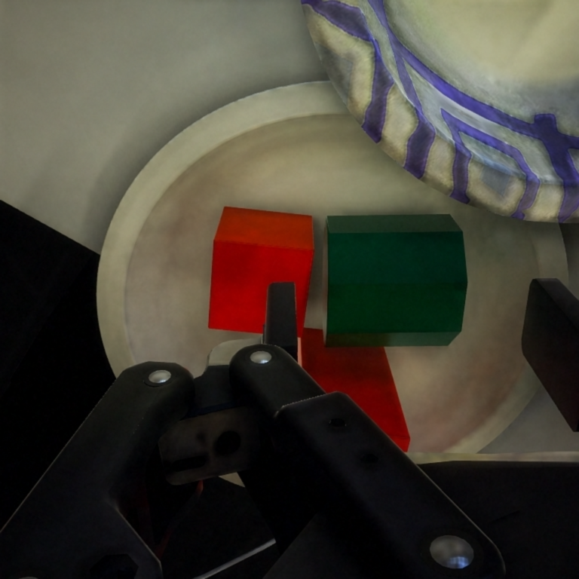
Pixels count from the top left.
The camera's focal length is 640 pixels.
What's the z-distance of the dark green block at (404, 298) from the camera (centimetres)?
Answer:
17.9
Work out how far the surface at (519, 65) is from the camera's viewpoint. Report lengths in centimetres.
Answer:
19.0
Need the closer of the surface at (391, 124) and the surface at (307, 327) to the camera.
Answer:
surface at (391, 124)
